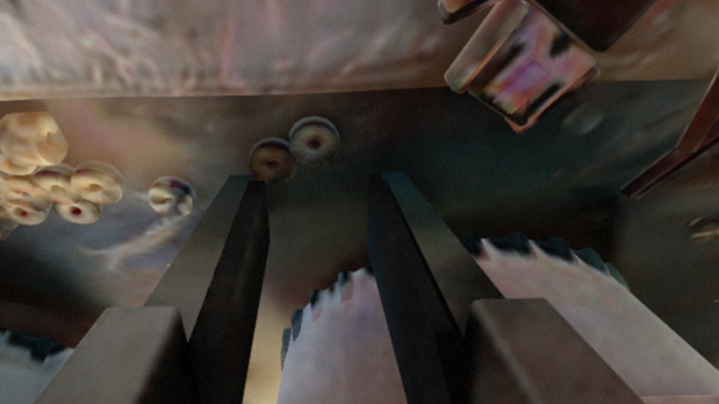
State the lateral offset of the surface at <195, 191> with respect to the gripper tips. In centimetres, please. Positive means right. -2.6
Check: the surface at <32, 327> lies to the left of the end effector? Yes.
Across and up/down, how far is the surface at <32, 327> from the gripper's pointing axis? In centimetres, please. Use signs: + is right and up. (-8.0, -4.3)
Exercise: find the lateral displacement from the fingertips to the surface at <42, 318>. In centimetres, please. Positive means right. -7.9
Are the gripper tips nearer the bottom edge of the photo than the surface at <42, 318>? No.
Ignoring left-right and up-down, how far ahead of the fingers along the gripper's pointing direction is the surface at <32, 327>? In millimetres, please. 11
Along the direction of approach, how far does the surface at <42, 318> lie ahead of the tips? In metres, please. 0.014
